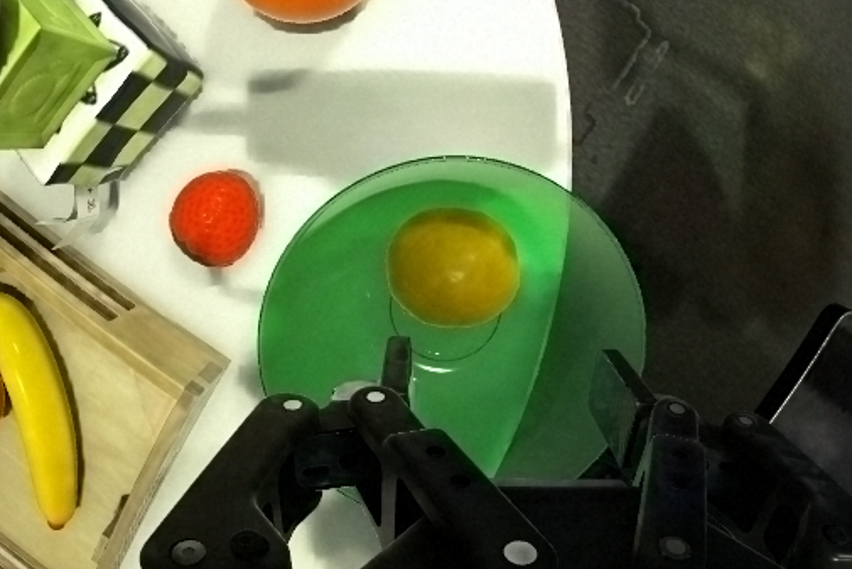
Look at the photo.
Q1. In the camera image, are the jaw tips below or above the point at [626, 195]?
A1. below

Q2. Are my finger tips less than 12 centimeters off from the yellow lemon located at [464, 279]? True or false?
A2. true

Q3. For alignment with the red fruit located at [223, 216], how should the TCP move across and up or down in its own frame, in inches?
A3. left 4.6, up 1.4

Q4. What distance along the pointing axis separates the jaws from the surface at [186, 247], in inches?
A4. 2.9

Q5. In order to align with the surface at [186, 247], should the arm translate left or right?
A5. left

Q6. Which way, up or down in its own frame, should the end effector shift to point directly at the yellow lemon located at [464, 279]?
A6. up

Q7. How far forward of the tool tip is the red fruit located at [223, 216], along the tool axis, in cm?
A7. 7.4

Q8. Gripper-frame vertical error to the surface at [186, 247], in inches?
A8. up 0.9

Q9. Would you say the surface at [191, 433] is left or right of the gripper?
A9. left

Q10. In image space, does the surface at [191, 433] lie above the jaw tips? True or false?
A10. false

